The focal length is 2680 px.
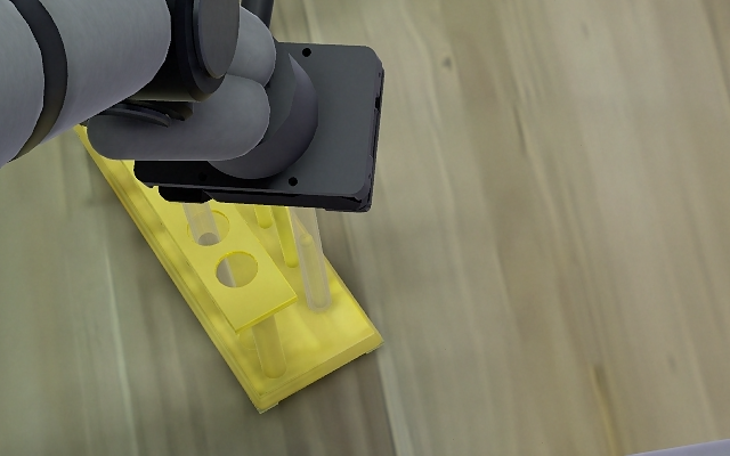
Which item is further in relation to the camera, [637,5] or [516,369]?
[637,5]

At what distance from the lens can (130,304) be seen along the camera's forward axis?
152.8 centimetres

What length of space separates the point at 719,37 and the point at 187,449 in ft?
1.320

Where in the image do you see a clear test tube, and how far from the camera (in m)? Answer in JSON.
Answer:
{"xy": [200, 216], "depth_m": 1.411}

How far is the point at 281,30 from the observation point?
5.312ft

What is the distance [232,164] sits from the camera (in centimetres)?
111.8

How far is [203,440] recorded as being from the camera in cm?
147.7

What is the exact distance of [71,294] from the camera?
5.036 ft

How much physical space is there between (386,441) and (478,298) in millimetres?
103

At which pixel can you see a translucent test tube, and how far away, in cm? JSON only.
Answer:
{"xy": [317, 303], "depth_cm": 149.1}

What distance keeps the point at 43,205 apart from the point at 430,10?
26.1 centimetres

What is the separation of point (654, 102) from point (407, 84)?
14.6 cm

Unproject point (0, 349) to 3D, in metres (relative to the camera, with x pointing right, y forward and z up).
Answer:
(-0.207, 1.520, -0.069)

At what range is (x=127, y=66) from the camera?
0.913 meters

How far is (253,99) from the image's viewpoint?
108.3 centimetres

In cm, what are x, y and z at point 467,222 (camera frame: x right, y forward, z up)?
(5.8, 153.5, 0.3)

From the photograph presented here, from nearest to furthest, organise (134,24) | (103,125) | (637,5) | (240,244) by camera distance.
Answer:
(134,24)
(103,125)
(240,244)
(637,5)

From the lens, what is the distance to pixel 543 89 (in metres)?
1.578

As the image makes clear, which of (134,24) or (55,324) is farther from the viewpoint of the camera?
(55,324)
